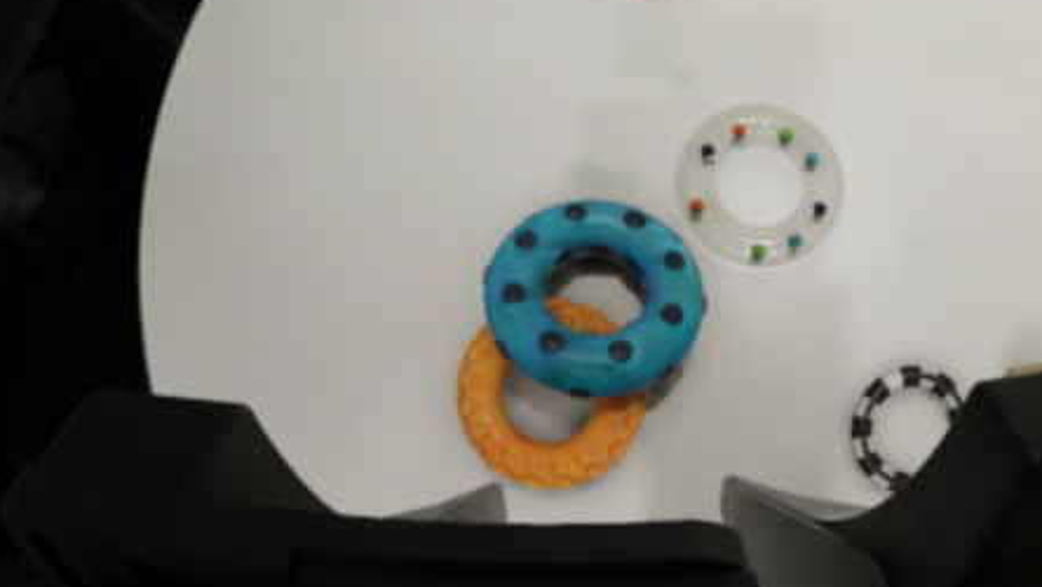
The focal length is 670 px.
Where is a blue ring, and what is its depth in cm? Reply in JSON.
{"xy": [639, 365], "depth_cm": 25.9}
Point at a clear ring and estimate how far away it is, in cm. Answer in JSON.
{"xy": [698, 177], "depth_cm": 30.6}
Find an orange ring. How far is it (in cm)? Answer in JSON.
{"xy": [510, 459], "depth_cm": 27.7}
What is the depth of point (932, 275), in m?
0.301
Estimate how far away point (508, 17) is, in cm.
37.1
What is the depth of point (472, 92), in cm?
36.0
